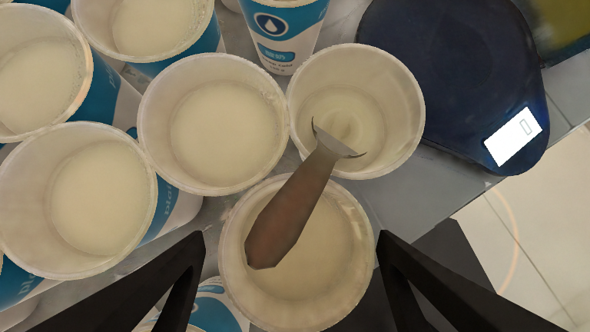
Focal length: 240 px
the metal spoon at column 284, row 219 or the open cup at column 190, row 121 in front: The metal spoon.
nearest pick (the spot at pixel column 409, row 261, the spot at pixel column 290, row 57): The spot at pixel column 409, row 261.
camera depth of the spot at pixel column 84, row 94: 11.2cm.
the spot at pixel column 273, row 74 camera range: 21.2cm.
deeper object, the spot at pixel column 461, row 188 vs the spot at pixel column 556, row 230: The spot at pixel column 556, row 230.
